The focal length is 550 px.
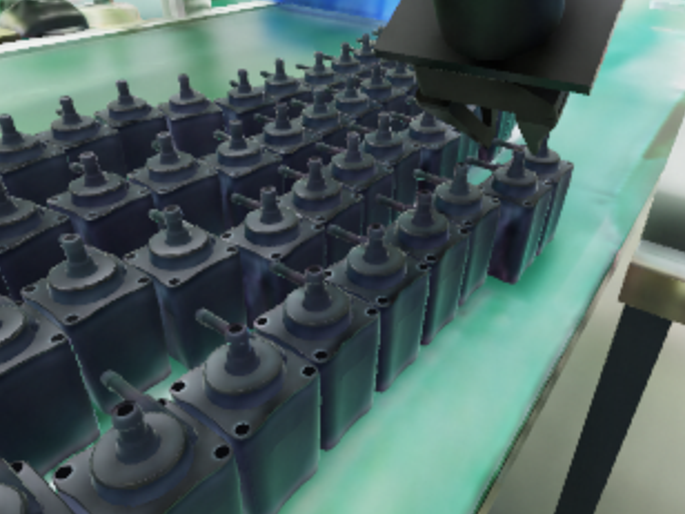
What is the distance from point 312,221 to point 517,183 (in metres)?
0.13

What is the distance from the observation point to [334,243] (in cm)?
33.1

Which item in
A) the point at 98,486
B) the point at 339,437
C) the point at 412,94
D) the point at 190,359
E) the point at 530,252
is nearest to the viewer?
the point at 98,486

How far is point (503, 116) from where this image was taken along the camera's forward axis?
1.672ft

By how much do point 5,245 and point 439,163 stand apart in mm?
271

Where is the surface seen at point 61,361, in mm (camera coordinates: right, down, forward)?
(-114, 43, 244)

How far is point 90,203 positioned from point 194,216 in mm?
61

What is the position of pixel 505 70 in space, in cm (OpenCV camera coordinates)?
(7.0, -8.0, 22.7)

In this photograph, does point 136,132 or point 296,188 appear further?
point 136,132

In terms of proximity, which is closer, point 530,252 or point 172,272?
point 172,272

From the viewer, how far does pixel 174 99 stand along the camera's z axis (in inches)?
18.29

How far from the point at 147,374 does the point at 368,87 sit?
1.030 ft

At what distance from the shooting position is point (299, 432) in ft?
0.74

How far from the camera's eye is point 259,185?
1.255ft

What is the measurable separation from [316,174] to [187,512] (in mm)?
195

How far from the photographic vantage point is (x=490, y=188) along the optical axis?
1.135 feet

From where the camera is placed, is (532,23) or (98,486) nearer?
(98,486)

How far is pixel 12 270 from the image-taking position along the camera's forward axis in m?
0.31

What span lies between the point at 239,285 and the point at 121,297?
0.06m

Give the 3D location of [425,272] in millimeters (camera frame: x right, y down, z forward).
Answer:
(43, 8, 272)

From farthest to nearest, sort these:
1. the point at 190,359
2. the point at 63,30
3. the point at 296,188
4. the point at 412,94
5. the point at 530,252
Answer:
the point at 63,30, the point at 412,94, the point at 530,252, the point at 296,188, the point at 190,359

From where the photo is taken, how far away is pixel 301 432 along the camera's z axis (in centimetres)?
22.8

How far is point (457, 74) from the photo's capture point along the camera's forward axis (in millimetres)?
247
